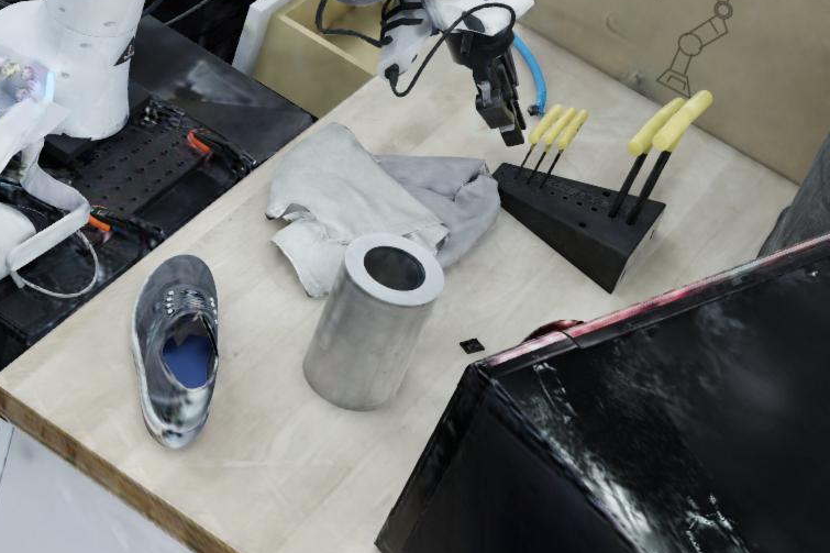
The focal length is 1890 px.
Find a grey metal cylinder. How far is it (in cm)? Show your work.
Position in the image: (369, 291)
Edges: (338, 407), (406, 238)
Apparent size = sqrt((406 - 338)^2 + (407 - 238)^2) = 182 px
True size ≈ 18.3 cm
Depth = focal length * true size / apparent size = 1890 * 18.3 / 182 = 190.0 cm
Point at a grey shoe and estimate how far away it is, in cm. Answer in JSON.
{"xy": [167, 394], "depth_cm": 177.0}
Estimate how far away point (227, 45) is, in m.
3.550
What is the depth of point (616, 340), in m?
1.631
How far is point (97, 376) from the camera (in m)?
1.842
